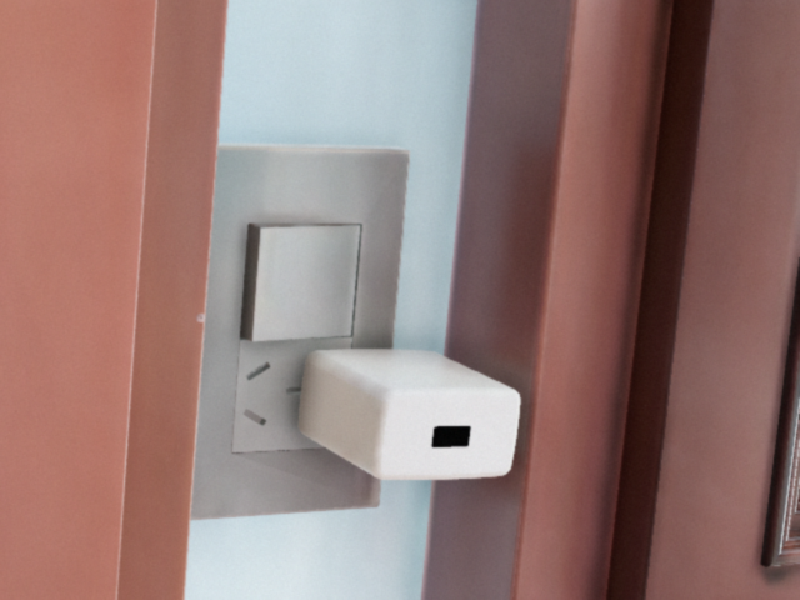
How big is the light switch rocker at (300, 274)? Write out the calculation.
Real span ≈ 3.7 cm
Edge pixels: (300, 224), (300, 338)
Span in pixels = 338 - 224 = 114 px
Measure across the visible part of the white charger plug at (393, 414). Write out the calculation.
Real span ≈ 7.0 cm
Edge pixels: (299, 414), (518, 414)
Span in pixels = 518 - 299 = 219 px
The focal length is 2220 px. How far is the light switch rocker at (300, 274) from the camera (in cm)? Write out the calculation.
Depth = focal length × real span / span in pixels = 2220 × 3.7 / 114 = 72.1 cm
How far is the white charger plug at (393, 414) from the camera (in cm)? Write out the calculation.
Depth = focal length × real span / span in pixels = 2220 × 7.0 / 219 = 71.0 cm
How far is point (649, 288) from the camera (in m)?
0.694
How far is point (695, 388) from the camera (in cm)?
69.2
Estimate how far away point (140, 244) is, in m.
0.597
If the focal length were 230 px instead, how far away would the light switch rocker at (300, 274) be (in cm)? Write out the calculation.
Depth = focal length × real span / span in pixels = 230 × 3.7 / 114 = 7.5 cm
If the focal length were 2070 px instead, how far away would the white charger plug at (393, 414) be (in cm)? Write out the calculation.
Depth = focal length × real span / span in pixels = 2070 × 7.0 / 219 = 66.2 cm
